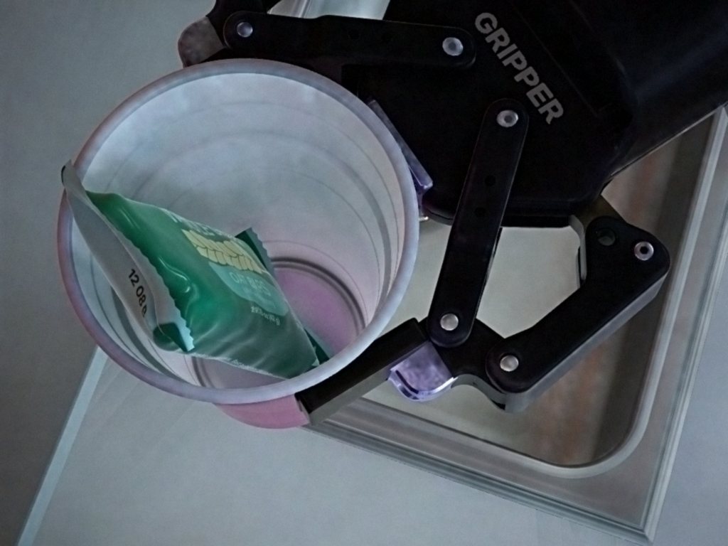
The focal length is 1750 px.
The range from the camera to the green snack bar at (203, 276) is 44.0 cm.
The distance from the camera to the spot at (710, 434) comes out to 116.5 cm.
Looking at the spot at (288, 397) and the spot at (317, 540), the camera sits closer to the spot at (288, 397).
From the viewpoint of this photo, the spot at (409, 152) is 47.4 cm away.
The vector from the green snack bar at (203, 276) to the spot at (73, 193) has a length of 3.8 cm.
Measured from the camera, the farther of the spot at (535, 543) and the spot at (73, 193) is the spot at (535, 543).
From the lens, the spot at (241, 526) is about 110.5 cm away.
